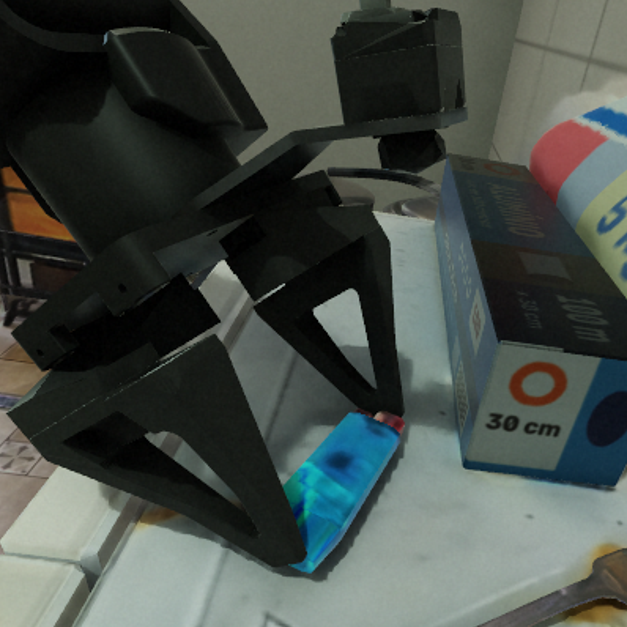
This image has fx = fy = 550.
Measure how far the point at (624, 139) and the blue lighter seen at (325, 522) are from each other. Tell me briefly.
Just about 341 mm.
Measure how far the point at (323, 471) and the point at (281, 503) are from each other. Tell me briefly.
Just about 43 mm.
Measure how far the point at (372, 249) and the point at (434, 621) are from each other. Tell me briefly.
Just about 135 mm.
Measure how far the point at (440, 393) and the point at (118, 495) are from each other. Tell me briefly.
Just about 154 mm.
What is the distance between the camera and the point at (624, 139)? Tell me briefly.
Roughly 364 mm.
Give me the range from the camera to the blue lighter seen at (325, 522). Answer in a sentence.
It's 176 mm away.
For this image, determine the depth of the point at (281, 503). Answer in a sentence.
It's about 156 mm away.
